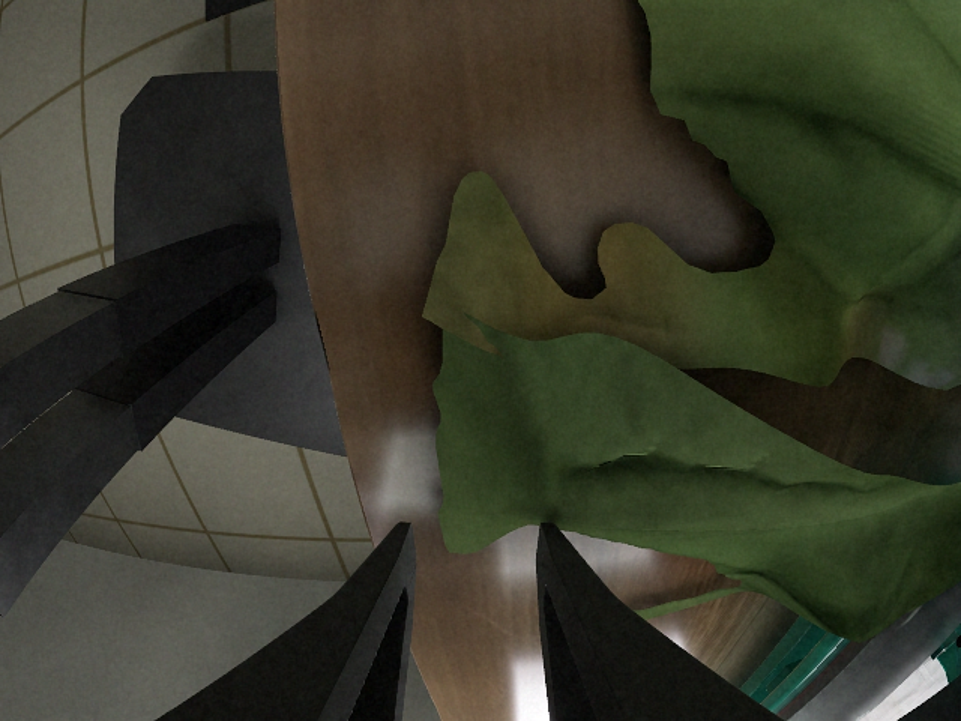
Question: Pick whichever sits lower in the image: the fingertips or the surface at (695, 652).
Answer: the surface at (695, 652)

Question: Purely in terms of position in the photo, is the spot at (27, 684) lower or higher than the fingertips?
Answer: lower

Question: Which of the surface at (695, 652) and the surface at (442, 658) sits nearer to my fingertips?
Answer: the surface at (442, 658)

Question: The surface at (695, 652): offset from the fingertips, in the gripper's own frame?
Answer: right by 110 mm, down by 125 mm and forward by 23 mm

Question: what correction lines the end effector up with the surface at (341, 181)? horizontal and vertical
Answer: left by 28 mm and up by 78 mm

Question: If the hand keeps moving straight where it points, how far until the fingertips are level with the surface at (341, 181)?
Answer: 20 mm

